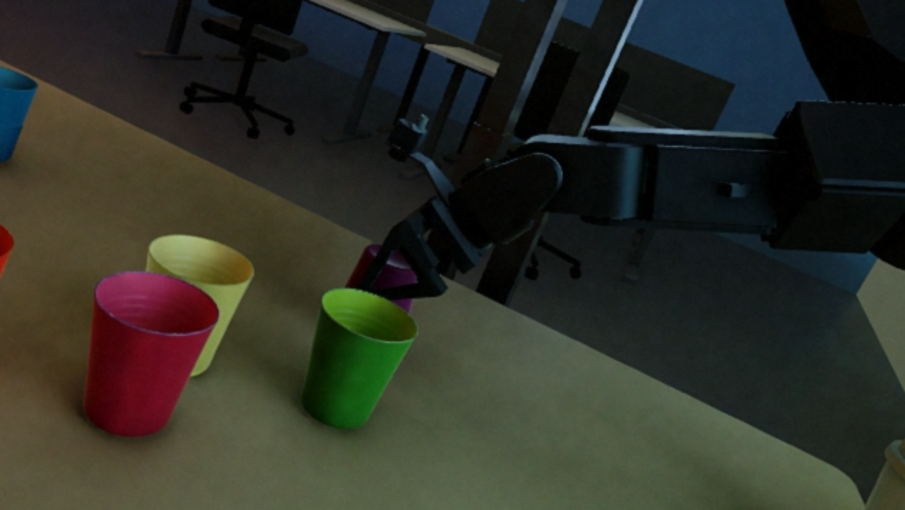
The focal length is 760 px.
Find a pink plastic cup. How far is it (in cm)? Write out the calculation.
Position in the image: (126, 339)
Edges: (143, 435), (159, 274)
Apparent size = √((159 - 143)² + (435 - 274)²) = 162 px
Real size ≈ 10.4 cm
Depth = focal length · real size / apparent size = 760 · 10.4 / 162 = 48.8 cm
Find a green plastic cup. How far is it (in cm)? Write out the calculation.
Position in the image: (353, 342)
Edges: (345, 428), (374, 294)
Apparent size = √((374 - 345)² + (428 - 294)²) = 137 px
Real size ≈ 10.5 cm
Depth = focal length · real size / apparent size = 760 · 10.5 / 137 = 58.2 cm
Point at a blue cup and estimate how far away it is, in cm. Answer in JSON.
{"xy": [0, 106], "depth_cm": 75.0}
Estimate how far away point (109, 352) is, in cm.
45.5
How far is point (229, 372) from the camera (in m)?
0.590
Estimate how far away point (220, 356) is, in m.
0.606
